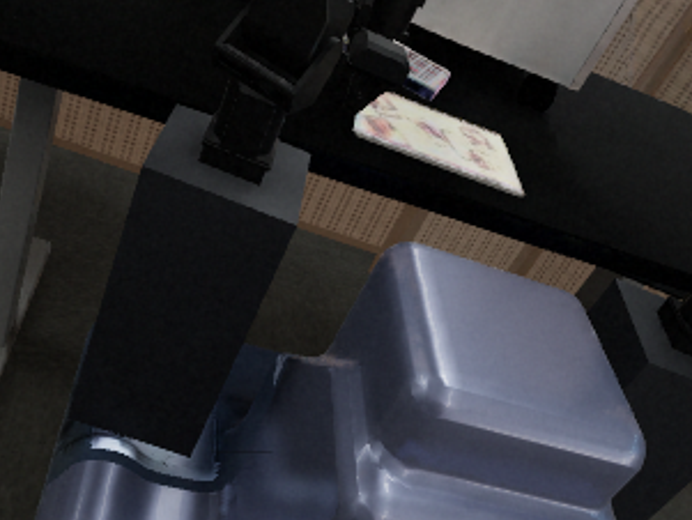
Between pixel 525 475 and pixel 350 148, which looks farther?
pixel 350 148

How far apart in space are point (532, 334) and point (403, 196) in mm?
262

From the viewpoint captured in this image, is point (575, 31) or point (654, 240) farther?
point (575, 31)

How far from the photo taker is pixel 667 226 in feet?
3.425

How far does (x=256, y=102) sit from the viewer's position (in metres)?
0.656

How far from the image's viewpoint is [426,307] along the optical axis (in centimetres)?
60.1

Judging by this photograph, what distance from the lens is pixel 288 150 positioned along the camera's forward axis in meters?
0.777

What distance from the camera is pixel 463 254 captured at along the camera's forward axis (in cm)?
213.1

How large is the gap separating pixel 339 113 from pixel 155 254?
30.1cm

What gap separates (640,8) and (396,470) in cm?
154.0

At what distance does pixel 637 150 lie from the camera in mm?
1257

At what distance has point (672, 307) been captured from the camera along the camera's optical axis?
806mm

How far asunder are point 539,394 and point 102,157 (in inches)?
59.89

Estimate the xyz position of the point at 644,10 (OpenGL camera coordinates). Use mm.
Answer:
(666, 555, -1780)

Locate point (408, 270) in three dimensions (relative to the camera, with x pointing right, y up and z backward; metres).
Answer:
(0.051, -0.009, -0.639)

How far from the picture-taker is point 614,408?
59.6cm

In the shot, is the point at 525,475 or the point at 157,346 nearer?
the point at 525,475
